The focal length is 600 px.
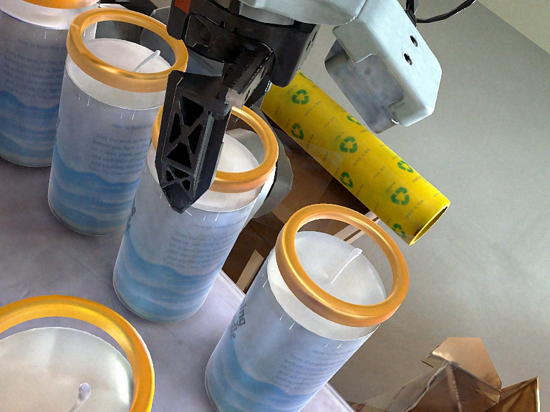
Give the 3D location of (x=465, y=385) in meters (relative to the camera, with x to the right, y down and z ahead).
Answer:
(0.332, 0.313, 1.035)

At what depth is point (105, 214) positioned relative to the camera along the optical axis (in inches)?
16.04

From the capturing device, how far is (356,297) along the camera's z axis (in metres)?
0.312

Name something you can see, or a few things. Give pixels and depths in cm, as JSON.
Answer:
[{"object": "candle jar", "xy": [324, 351], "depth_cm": 29.4}]

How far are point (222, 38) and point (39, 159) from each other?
0.246 metres

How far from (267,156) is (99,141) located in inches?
4.25

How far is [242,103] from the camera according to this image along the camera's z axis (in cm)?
23.2

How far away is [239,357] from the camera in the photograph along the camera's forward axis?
0.330 metres

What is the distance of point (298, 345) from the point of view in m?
0.295

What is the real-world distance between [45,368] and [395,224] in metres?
0.761

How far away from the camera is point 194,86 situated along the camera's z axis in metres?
0.237

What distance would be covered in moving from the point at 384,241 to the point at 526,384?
3.046ft

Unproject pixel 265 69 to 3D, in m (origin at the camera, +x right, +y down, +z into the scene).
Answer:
(-0.004, -0.058, 0.253)

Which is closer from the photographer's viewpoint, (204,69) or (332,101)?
(204,69)

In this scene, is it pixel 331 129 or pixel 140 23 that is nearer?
pixel 140 23

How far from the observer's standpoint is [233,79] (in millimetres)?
233

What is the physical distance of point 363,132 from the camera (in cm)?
96.7

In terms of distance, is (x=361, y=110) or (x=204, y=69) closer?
(x=361, y=110)
